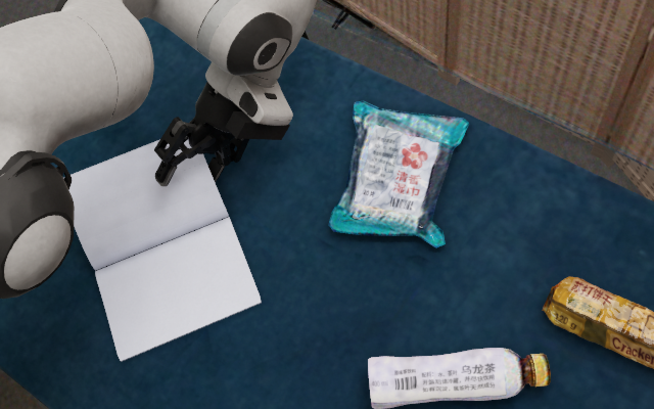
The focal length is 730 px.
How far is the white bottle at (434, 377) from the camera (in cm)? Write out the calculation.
Physical size ≈ 20.5 cm
Opposite edges: (369, 383), (535, 370)
Size in pixels = √((535 - 369)² + (383 - 370)²) = 167 px
Depth = focal length · physical size / size in pixels = 730 · 20.5 / 167 = 89.6 cm
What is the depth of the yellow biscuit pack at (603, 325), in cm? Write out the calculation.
Physical size ≈ 7.0 cm
Opposite edges: (595, 343), (617, 295)
Size in pixels = √((617 - 595)² + (343 - 295)²) = 53 px
Depth = focal length · physical size / size in pixels = 730 · 7.0 / 53 = 96.4 cm
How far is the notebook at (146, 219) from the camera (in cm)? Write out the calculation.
Physical size ≈ 28.4 cm
Opposite edges: (121, 154), (191, 332)
Size in pixels = √((191 - 121)² + (332 - 154)²) = 191 px
Depth = focal length · physical size / size in pixels = 730 · 28.4 / 191 = 108.5 cm
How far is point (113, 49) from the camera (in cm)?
64.1
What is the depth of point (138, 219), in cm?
106.9
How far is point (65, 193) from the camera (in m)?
0.593
